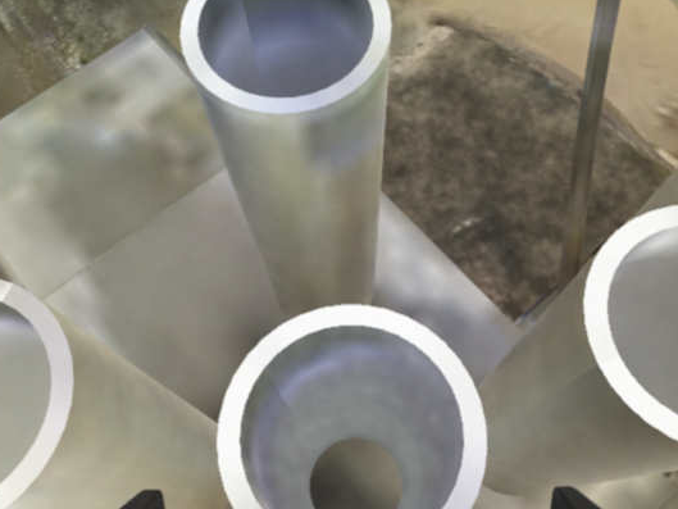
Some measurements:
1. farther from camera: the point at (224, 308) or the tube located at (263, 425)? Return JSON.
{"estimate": "point at (224, 308)"}
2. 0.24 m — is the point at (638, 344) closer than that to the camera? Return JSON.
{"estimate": true}
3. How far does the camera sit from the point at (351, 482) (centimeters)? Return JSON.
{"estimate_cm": 26.3}
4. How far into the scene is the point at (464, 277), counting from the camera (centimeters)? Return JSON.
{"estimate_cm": 29.5}
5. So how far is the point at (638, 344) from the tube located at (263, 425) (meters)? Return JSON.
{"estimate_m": 0.107}
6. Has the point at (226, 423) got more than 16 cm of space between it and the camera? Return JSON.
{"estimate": false}
